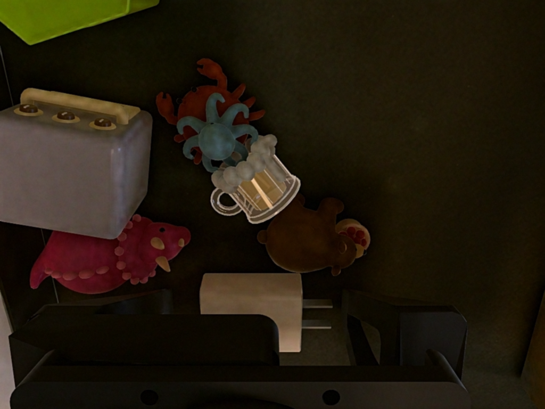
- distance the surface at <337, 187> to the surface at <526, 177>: 7.8 centimetres
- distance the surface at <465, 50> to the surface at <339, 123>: 5.1 centimetres
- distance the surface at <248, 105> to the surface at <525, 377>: 19.4 centimetres
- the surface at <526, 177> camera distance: 17.5 centimetres
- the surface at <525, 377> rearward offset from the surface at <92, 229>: 7.4 centimetres
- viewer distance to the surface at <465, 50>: 15.4 centimetres
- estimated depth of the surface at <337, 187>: 17.7 centimetres
